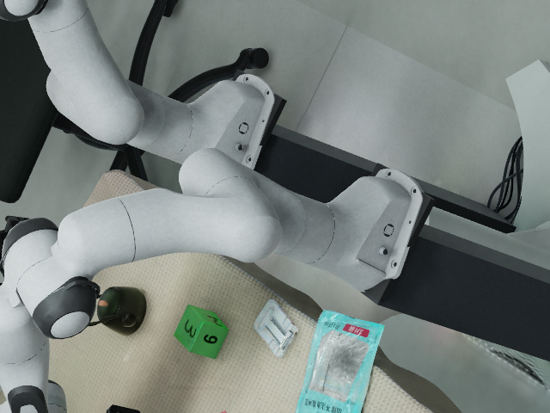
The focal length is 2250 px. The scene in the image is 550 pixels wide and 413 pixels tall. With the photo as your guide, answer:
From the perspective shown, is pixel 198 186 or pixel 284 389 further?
pixel 284 389

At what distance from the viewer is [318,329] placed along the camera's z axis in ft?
13.23

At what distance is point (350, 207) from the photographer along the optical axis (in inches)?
153.73

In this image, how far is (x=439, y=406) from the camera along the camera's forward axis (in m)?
3.89

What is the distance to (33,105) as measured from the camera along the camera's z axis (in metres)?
5.43

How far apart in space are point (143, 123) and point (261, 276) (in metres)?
0.37

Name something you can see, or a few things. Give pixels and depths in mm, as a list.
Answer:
- dark green teapot (111, 297): 4430 mm
- green number cube (193, 322): 4218 mm
- dark green kettle (131, 303): 4425 mm
- teal package (322, 385): 3965 mm
- light grey rectangular slab (278, 323): 4122 mm

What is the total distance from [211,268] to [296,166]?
0.26 meters

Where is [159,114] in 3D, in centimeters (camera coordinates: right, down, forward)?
(-21.6, -17.1, 420.5)

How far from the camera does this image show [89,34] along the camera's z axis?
4052 millimetres

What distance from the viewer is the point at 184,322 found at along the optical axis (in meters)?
4.24

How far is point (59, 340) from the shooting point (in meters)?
4.64

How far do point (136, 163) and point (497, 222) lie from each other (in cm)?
129.2

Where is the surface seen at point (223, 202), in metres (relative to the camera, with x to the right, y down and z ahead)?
(-0.085, -0.006, 3.699)

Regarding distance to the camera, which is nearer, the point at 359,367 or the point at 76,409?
the point at 359,367

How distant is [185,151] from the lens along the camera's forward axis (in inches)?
167.77

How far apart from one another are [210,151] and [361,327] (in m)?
0.42

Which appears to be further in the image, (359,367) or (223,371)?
(223,371)
